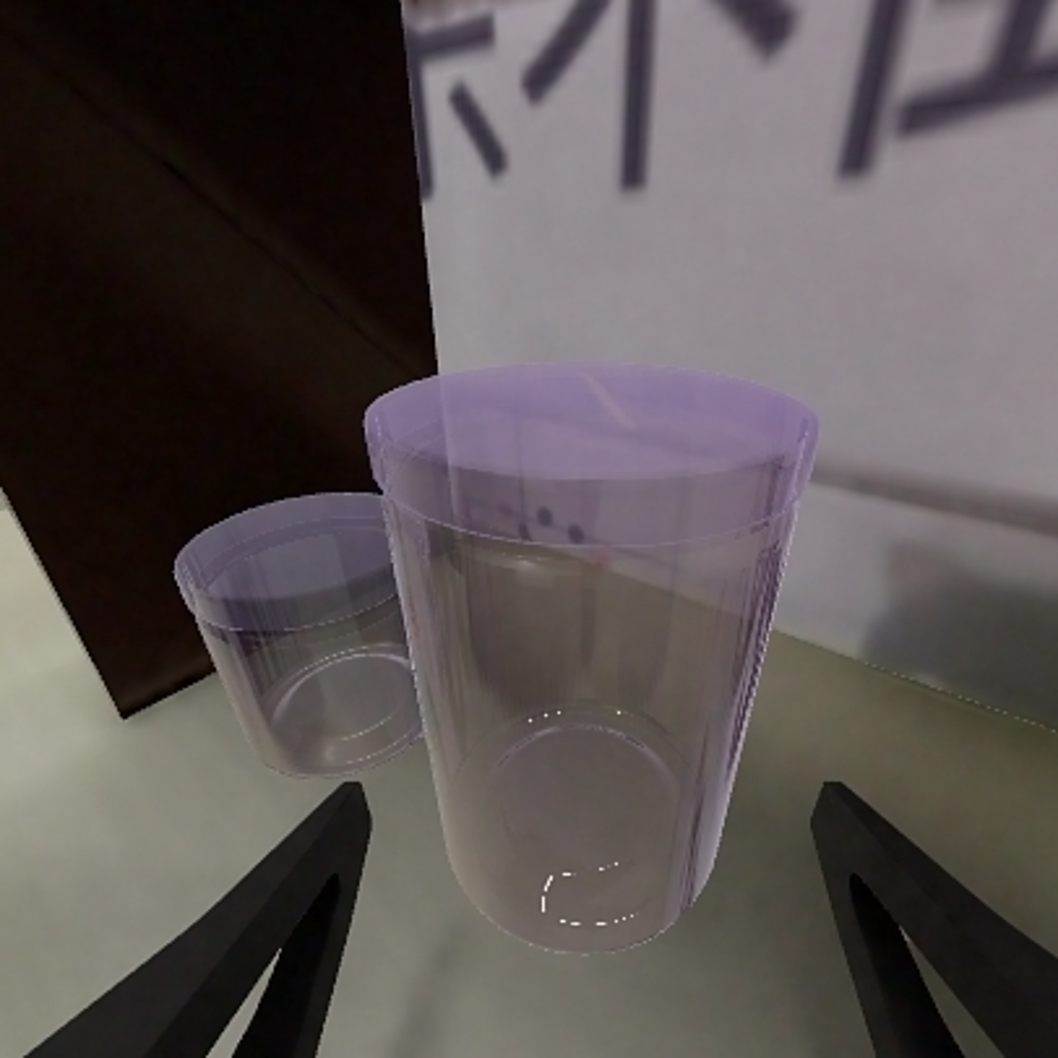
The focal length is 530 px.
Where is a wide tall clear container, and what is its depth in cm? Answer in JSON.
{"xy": [634, 668], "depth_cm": 9.5}
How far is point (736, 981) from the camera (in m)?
0.144
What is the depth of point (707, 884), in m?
0.166
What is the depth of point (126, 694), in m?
0.219
